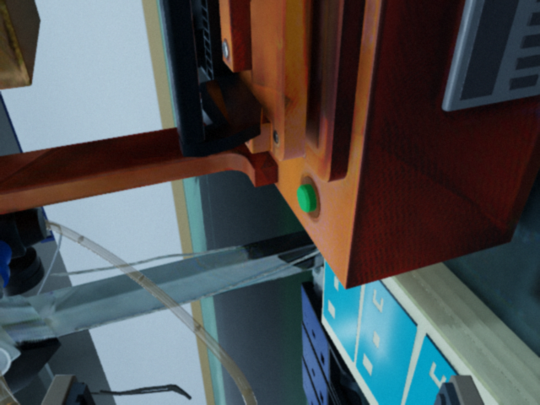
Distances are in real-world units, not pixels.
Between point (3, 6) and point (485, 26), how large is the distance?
204 mm

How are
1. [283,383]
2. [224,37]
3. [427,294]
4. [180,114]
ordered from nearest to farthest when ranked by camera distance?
1. [180,114]
2. [224,37]
3. [427,294]
4. [283,383]

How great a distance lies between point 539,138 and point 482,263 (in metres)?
0.12

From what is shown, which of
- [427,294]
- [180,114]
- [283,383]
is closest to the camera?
[180,114]

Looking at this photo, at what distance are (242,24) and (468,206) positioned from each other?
0.15 m

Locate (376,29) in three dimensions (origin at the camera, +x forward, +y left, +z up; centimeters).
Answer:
(17.1, -3.9, 6.3)

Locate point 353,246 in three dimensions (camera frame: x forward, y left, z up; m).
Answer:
(0.233, -0.042, -0.022)

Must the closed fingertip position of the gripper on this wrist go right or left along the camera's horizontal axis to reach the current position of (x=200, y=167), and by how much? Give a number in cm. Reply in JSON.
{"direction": "left", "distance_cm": 4.8}

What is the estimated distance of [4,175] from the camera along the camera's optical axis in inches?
12.15

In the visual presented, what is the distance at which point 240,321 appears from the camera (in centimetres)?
138.1

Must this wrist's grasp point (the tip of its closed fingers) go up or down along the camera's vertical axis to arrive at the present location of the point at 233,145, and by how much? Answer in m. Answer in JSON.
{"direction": "up", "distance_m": 0.062}

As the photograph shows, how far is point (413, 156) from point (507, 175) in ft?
0.22

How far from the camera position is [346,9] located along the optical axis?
0.17 metres

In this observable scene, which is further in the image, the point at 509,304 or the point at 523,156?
the point at 509,304

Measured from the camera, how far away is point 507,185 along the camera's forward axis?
0.814 feet

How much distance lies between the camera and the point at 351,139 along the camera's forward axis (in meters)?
0.21

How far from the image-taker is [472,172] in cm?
23.2

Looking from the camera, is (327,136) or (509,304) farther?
(509,304)

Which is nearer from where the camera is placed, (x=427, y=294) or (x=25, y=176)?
(x=25, y=176)

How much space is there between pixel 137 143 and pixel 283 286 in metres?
0.54

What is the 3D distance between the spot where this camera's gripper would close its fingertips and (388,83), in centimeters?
11.9

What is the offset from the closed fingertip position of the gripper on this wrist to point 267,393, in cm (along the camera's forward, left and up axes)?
(109.0, 0.4, -45.8)

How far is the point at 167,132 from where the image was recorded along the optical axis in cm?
35.7

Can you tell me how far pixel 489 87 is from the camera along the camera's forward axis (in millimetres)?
198

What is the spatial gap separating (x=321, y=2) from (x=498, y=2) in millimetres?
66

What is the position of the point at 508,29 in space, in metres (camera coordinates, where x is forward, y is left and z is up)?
(0.184, -0.094, 0.068)

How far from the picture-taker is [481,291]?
0.33 meters
